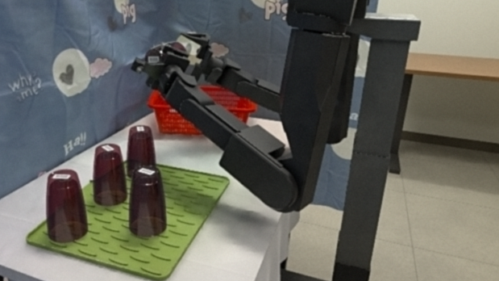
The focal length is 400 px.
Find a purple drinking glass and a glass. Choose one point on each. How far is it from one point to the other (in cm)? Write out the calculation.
Purple drinking glass: at (69, 208), depth ≈ 74.9 cm
Glass: at (147, 204), depth ≈ 76.6 cm
Difference across the image ≈ 14.1 cm
Depth difference = 76.6 − 74.9 = 1.7 cm
Total distance = √(difference across the image² + depth difference²) = √(14.1² + 1.7²) = 14.2 cm
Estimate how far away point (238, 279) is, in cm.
68.7
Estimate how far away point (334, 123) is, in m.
1.096
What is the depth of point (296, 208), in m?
0.746
